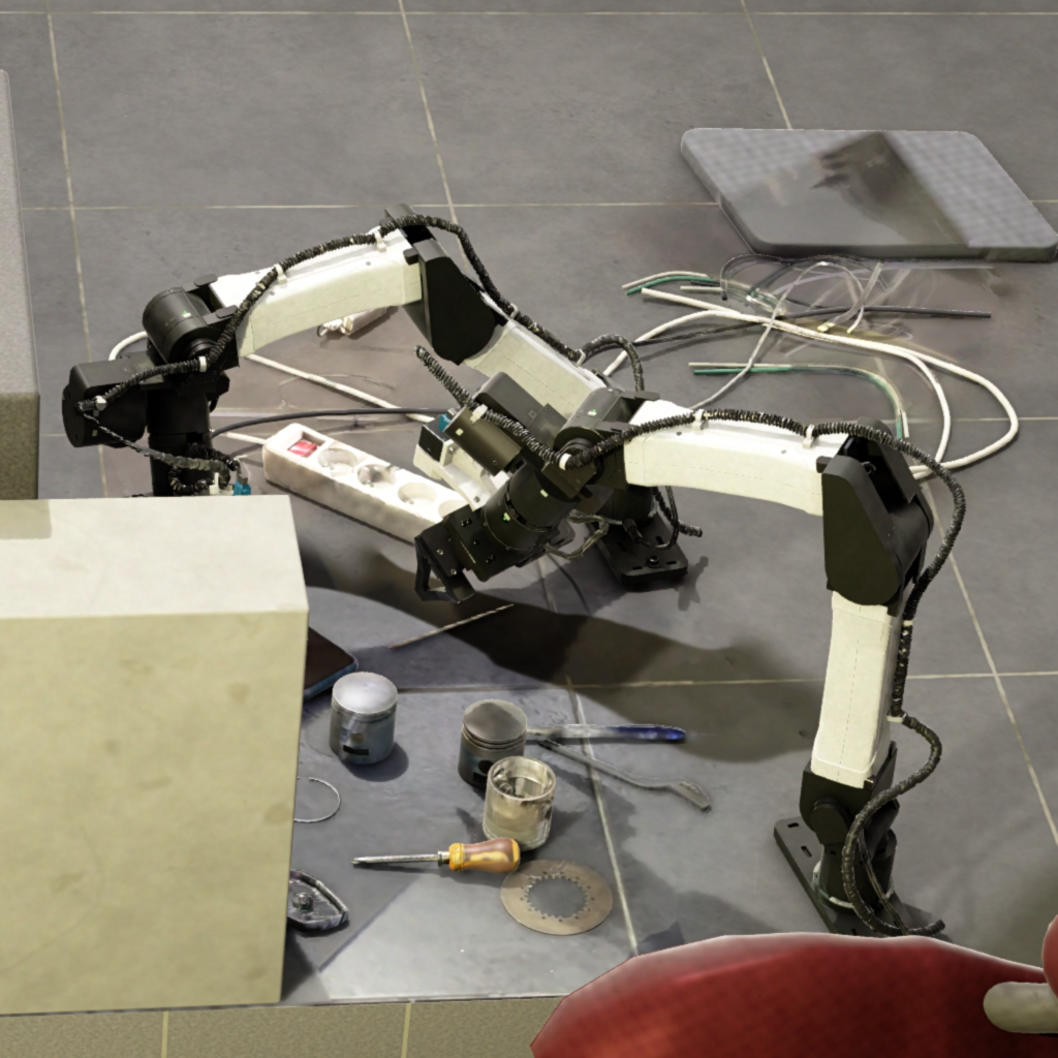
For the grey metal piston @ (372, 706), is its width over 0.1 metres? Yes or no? No.
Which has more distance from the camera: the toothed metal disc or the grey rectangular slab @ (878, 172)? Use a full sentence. Of the grey rectangular slab @ (878, 172) and the toothed metal disc, the more remote from the camera is the grey rectangular slab.
